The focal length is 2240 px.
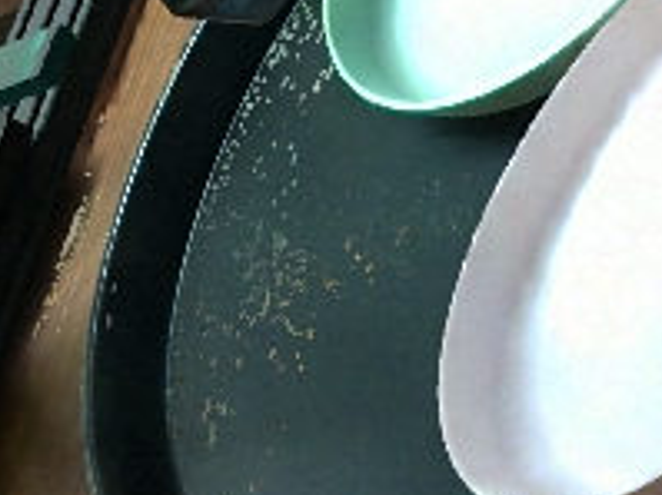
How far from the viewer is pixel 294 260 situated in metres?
0.711

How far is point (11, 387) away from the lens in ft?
2.699

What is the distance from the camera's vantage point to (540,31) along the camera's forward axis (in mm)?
661

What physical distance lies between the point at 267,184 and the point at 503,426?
0.660 feet

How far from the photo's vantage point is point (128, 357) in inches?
29.01

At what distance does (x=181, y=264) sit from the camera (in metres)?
0.763

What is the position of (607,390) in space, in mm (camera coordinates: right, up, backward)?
(67, -35, -543)

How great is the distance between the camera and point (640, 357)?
0.538m

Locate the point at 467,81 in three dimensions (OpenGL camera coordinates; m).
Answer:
(0.041, 0.050, -0.679)

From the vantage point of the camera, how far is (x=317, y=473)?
0.646 metres

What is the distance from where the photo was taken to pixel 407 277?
659mm

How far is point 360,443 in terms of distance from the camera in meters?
0.637

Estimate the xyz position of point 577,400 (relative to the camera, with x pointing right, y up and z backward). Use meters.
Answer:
(0.061, -0.038, -0.553)
